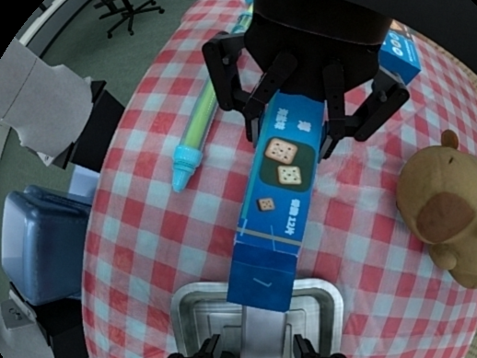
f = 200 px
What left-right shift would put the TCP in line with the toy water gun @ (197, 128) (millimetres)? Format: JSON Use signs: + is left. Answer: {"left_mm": 63}
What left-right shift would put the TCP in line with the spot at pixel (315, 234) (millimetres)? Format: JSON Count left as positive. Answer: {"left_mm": -63}
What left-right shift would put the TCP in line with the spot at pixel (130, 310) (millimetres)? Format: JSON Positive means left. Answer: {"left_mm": 165}
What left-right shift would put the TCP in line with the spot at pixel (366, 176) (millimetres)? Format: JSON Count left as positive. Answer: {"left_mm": -131}
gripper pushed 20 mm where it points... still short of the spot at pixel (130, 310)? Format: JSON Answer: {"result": true}
